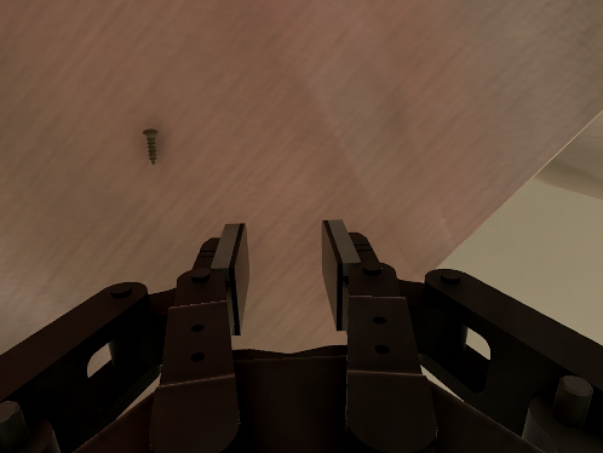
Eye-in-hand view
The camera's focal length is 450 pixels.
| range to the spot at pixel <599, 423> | 7.6 centimeters |
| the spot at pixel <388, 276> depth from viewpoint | 11.3 centimeters |
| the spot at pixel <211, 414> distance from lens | 6.1 centimeters |
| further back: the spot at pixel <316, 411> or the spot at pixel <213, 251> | the spot at pixel <213, 251> |
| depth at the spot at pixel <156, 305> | 11.2 centimeters |
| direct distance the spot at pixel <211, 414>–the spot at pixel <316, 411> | 1.9 centimeters |
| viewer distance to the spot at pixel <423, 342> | 11.3 centimeters |
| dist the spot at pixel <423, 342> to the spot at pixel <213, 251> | 6.9 centimeters |
